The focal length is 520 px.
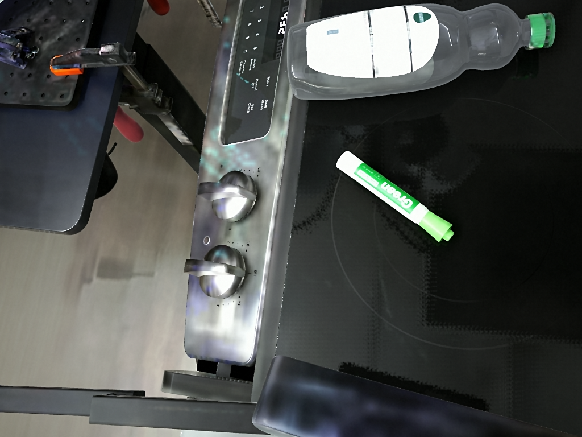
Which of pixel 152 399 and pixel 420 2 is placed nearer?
pixel 152 399

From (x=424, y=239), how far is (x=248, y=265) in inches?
6.45

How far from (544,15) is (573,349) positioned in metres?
0.287

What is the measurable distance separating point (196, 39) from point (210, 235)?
132.1 cm

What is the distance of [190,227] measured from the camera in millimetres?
1520

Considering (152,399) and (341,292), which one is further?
(341,292)

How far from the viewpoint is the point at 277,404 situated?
0.251m

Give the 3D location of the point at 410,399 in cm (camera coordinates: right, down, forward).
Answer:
(5.6, 8.5, 24.5)

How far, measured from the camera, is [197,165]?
1.153 metres

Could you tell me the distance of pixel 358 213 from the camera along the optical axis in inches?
18.97

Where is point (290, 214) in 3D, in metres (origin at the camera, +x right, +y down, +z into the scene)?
(-0.001, -0.004, 0.494)

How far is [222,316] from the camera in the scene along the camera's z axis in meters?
0.497

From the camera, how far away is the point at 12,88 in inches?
24.75

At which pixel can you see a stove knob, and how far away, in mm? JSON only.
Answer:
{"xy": [234, 205], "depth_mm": 504}

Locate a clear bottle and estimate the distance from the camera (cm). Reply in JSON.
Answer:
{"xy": [401, 66], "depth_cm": 46.2}

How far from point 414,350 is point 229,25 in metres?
0.426

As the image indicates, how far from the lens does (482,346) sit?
0.432 metres

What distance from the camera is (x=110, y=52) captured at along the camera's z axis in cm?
57.6

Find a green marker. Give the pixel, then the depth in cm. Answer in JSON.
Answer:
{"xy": [353, 169], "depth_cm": 47.6}

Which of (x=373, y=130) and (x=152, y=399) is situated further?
(x=373, y=130)
